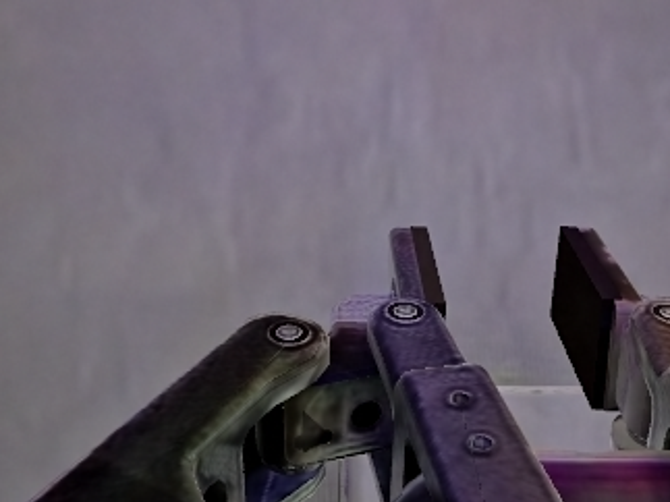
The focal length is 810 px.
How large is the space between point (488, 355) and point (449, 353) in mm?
111

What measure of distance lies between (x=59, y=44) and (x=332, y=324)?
136 millimetres

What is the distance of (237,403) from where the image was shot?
4.18 inches

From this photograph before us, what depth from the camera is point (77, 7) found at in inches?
8.99

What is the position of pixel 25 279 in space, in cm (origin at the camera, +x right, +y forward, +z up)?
(-8.0, 21.3, -0.7)

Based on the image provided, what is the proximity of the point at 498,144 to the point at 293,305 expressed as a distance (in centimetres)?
7.6

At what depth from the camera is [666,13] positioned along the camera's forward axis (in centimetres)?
24.8

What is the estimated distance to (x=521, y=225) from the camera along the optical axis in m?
0.231

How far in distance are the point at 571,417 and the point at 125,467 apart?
0.154 meters

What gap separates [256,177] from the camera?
0.738 feet

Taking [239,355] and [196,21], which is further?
[196,21]

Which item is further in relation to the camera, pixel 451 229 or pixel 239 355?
pixel 451 229

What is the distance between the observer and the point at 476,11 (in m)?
0.241

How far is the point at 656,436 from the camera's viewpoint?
4.28 inches

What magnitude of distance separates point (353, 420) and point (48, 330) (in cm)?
11.6

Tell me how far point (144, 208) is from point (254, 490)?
0.115m

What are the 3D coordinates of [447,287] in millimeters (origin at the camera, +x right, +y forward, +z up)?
(31, 225, -10)

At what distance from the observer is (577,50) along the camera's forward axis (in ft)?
0.796

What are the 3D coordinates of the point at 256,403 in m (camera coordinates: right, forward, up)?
(-0.011, 0.109, -0.020)

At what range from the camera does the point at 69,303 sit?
8.40 inches
